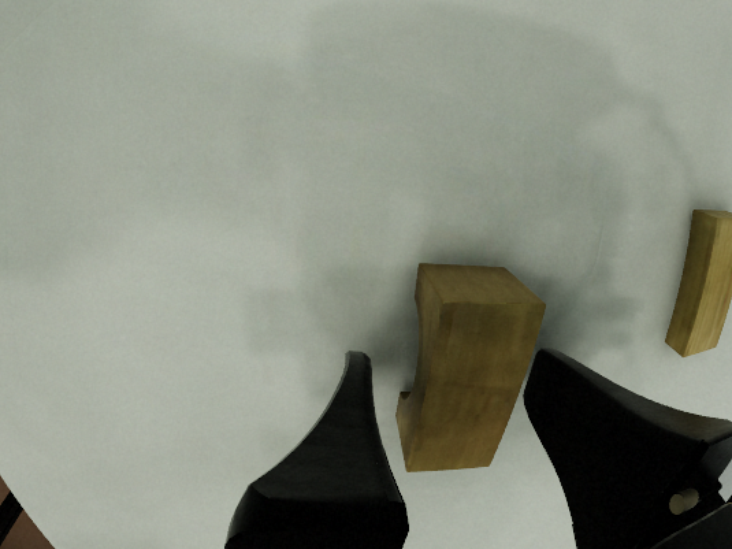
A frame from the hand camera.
Operator: From where the fingers are now, what move reaches point 18,284? Give all three directions. (in m) Roughly is fine.
Robot: left 0.16 m; up 0.02 m; forward 0.01 m
Operator: Is point 460,244 within 0.05 m of the gripper's line of approach?
Robot: yes
Operator: What three-part shift, in the hand's frame, reaches point 593,80 (m)? Roughly is fine.
Robot: right 0.04 m; up 0.10 m; forward 0.01 m
